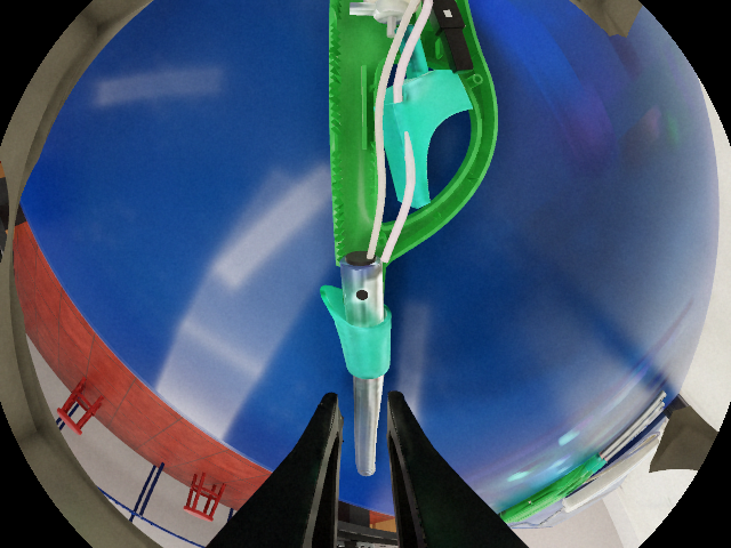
What distance is the metal tube located at (359, 311) from the camera at? No need to be exact.
3 in
What's the 3D distance the green lighter located at (577, 474) to the metal tube located at (359, 311)? No need to be exact.
14 in
Find the depth of the green lighter located at (577, 474). No need to be exact.
7 in
